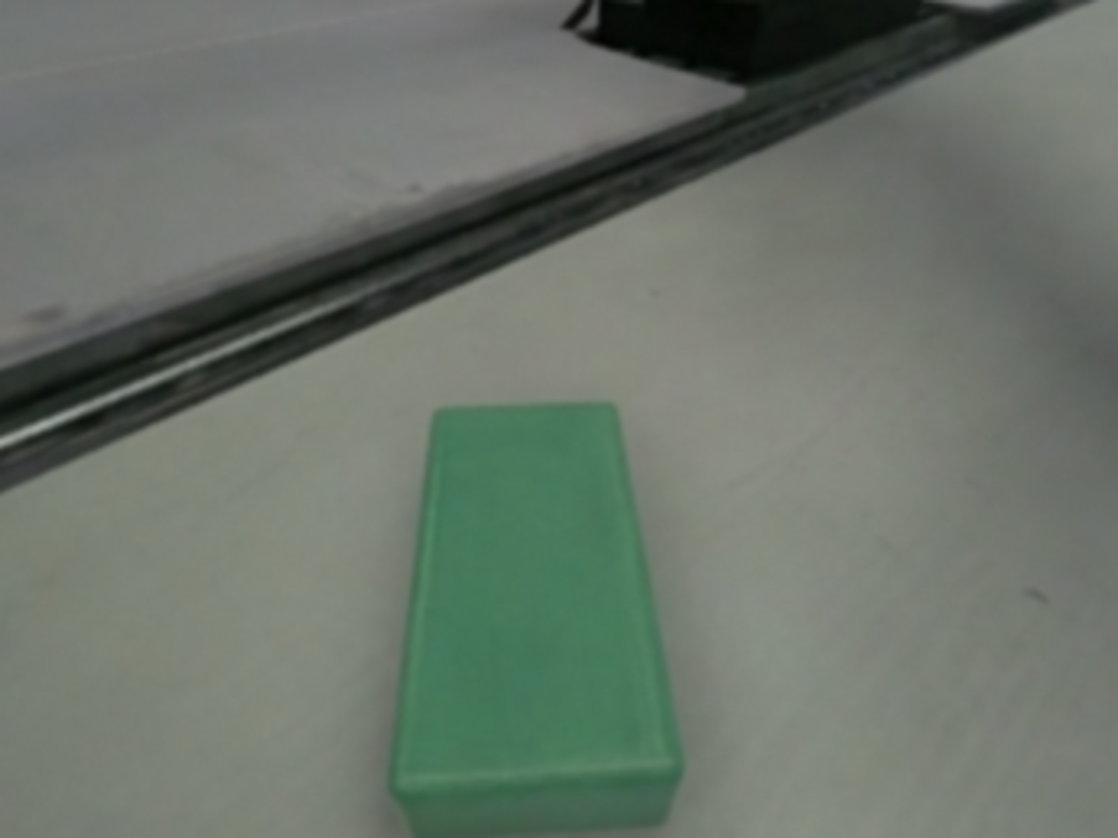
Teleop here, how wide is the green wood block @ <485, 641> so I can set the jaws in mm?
roughly 29 mm
